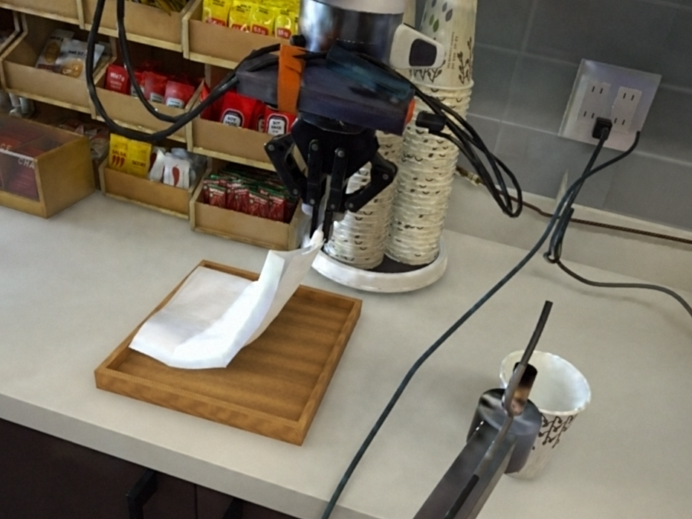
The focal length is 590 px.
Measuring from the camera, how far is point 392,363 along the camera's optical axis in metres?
0.73

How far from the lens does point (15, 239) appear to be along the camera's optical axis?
873 mm

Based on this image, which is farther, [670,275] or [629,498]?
[670,275]

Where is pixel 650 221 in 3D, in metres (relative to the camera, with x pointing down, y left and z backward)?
(-0.061, -0.498, -0.941)

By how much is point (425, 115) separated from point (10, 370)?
522 mm

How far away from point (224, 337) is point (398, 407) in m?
0.21

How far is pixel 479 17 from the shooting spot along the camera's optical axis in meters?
0.88

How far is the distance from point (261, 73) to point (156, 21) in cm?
45.3

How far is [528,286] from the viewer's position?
3.014ft

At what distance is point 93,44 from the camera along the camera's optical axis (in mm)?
469

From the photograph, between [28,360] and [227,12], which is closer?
[28,360]

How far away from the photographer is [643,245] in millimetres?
949

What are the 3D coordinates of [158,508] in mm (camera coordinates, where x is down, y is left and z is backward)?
(285, 214, -694)

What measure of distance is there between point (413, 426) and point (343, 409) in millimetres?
80

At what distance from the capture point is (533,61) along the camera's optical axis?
88.5 centimetres

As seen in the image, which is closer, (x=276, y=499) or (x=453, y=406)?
(x=276, y=499)

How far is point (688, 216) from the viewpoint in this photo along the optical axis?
3.012 feet
